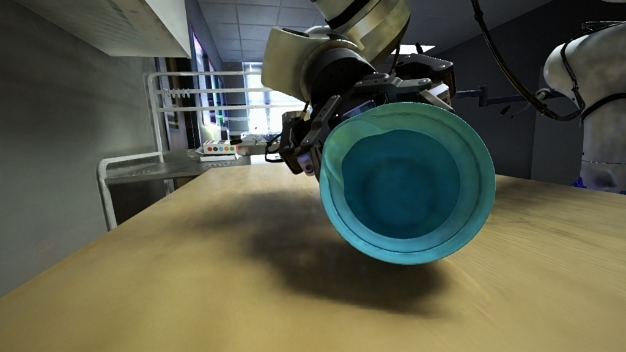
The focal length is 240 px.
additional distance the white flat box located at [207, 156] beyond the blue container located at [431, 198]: 104.9 centimetres
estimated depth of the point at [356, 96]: 21.9 centimetres
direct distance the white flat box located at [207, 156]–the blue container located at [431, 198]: 123.9 centimetres
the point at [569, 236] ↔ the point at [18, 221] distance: 96.1 centimetres
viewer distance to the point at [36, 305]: 16.3 centimetres
